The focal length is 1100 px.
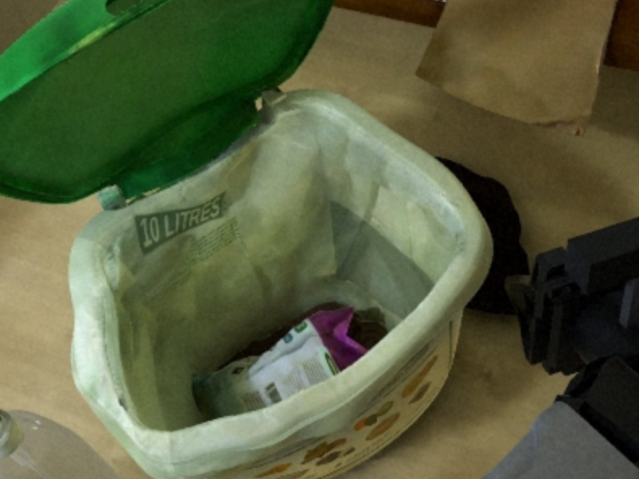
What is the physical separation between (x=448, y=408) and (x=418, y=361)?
0.443 feet

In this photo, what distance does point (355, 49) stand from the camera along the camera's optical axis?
42.96 inches

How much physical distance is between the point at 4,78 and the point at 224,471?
0.967ft

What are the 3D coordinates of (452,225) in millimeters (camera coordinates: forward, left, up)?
(738, -87, 9)

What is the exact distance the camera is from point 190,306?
0.821m

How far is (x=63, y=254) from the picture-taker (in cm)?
102.2

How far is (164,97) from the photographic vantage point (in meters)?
0.735

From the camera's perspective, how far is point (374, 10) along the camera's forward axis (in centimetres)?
95.0

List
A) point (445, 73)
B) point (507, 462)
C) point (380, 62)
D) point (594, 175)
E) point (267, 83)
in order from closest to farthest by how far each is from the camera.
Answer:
point (507, 462)
point (267, 83)
point (445, 73)
point (594, 175)
point (380, 62)

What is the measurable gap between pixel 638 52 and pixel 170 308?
0.408m

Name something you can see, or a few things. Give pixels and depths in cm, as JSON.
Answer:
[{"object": "brown paper", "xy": [505, 49], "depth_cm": 88.1}, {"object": "bin", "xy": [167, 55], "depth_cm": 70.3}]

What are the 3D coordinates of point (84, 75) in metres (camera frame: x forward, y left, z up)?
(0.666, 0.143, 0.101)

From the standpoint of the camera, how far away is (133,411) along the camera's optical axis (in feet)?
2.295

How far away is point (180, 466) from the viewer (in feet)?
2.266

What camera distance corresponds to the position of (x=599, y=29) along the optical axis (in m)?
0.865

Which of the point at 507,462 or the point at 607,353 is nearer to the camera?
the point at 507,462

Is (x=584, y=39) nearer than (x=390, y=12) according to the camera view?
Yes

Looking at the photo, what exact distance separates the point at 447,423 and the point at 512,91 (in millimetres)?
267
